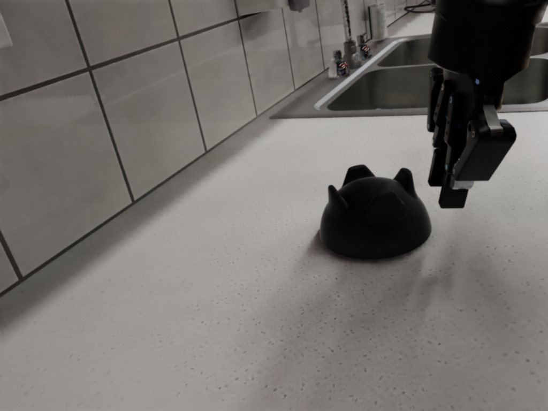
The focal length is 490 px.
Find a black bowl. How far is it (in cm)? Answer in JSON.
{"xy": [360, 221], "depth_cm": 49.8}
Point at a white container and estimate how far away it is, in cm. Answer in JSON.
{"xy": [378, 13], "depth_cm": 159.3}
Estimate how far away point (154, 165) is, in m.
0.77
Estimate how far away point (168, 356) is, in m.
0.42
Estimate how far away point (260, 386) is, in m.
0.38
